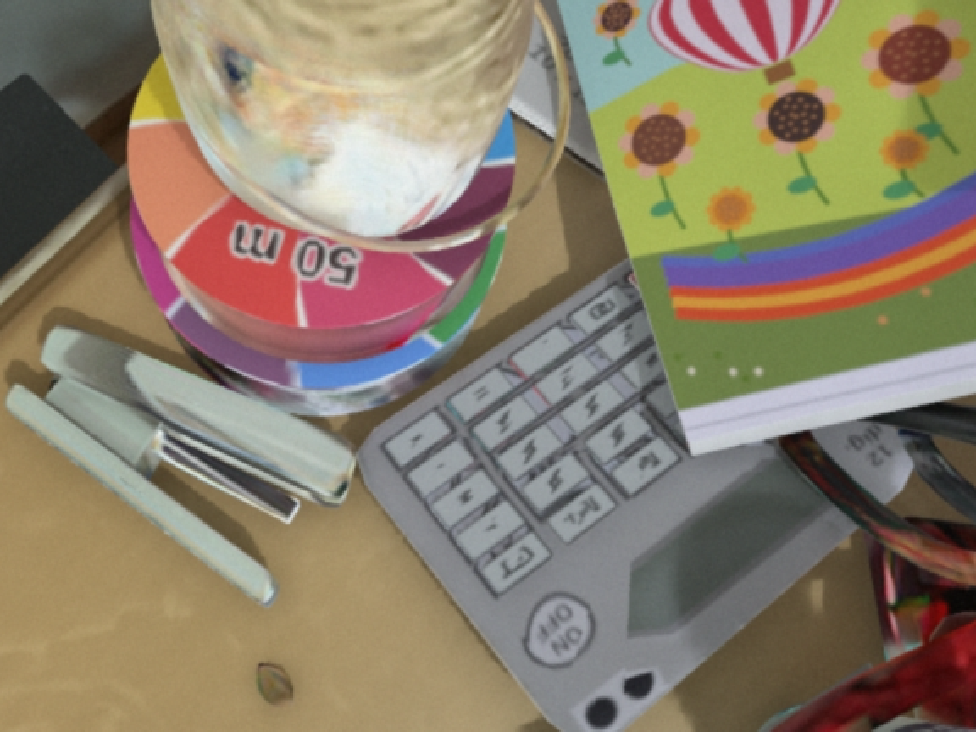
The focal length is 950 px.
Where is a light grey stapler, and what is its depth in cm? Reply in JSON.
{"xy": [97, 404], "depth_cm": 32.0}
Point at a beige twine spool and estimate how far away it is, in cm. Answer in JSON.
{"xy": [375, 83], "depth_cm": 20.7}
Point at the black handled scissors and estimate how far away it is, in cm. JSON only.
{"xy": [919, 434], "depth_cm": 30.8}
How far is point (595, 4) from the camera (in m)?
0.37
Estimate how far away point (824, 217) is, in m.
0.31
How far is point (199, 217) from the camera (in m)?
0.28
